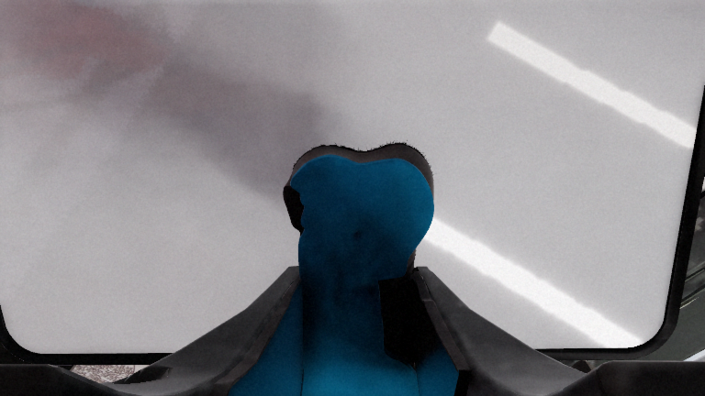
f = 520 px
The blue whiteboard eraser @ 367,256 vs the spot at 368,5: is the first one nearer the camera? Yes.
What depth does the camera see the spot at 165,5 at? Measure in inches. 7.5 inches.
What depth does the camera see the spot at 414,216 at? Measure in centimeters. 12.5 centimeters.
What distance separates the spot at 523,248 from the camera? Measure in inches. 8.5 inches.
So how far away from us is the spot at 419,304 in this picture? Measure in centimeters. 12.4 centimeters.
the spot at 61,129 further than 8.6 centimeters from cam Yes.
